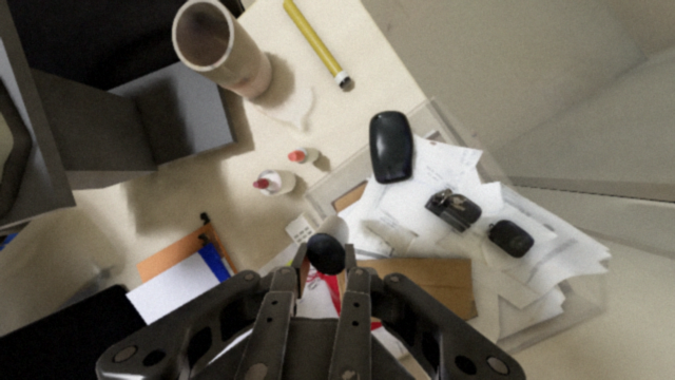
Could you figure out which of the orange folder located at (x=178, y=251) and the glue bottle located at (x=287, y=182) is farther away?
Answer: the orange folder
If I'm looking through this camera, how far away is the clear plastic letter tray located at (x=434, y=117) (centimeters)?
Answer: 29.8 cm
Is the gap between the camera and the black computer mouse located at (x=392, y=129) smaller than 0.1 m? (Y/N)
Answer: N
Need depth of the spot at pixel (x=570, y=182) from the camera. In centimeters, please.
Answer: 46.2 cm
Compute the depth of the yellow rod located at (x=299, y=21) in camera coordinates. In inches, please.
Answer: 12.9 in
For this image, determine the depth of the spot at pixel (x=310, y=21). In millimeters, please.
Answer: 344 mm
